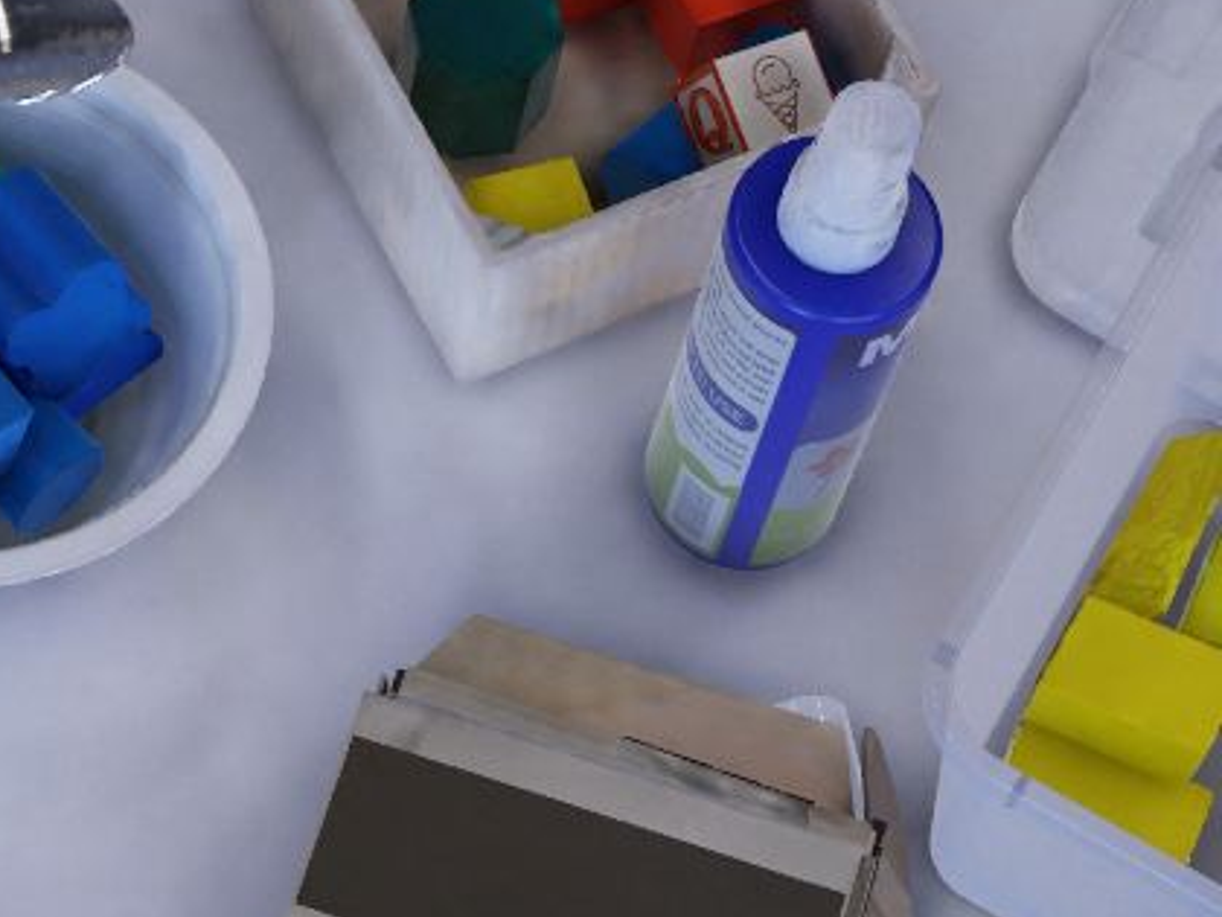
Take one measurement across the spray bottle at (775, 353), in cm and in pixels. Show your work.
True span ~ 5.0 cm
Opposite edges: (690, 323), (886, 394)
Span in pixels = sqrt((886 - 690)**2 + (394 - 323)**2) = 208 px
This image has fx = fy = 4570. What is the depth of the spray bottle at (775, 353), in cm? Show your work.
Depth = focal length * true span / span in pixels = 4570 * 5.0 / 208 = 109.9 cm
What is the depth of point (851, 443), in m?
1.104
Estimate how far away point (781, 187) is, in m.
1.050
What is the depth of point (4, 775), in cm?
111.9
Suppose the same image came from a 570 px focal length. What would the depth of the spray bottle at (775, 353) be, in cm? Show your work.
Depth = focal length * true span / span in pixels = 570 * 5.0 / 208 = 13.7 cm
